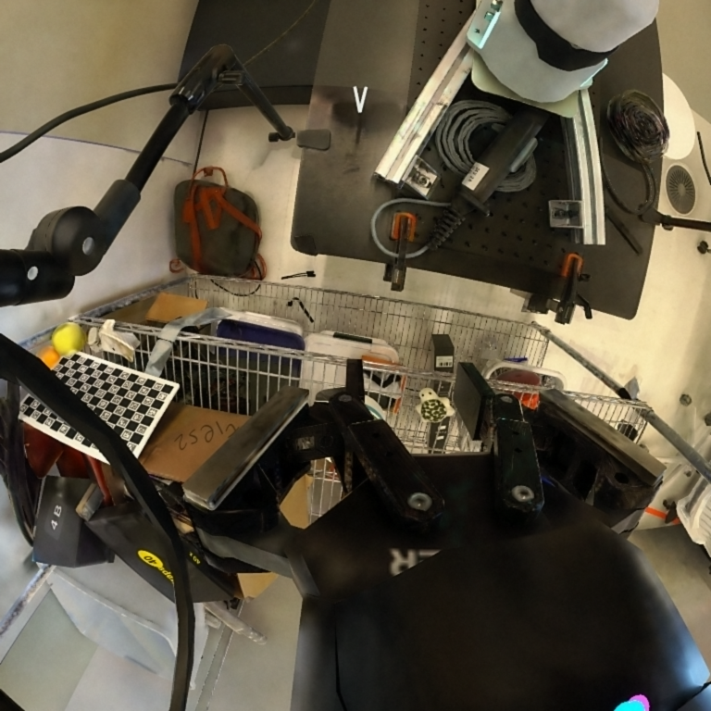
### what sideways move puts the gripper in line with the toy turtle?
3.9 inches right

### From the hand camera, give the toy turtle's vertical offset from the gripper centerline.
8.5 inches down

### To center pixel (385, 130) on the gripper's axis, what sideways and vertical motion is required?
0.6 inches right, then 8.4 inches up

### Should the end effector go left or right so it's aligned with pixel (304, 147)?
Left

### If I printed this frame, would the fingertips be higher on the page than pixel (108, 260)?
No

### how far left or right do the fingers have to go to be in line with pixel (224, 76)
4.2 inches left

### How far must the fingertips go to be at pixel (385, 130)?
16.2 inches

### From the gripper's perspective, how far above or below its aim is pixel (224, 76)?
6.9 inches up

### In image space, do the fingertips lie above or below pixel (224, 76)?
Below

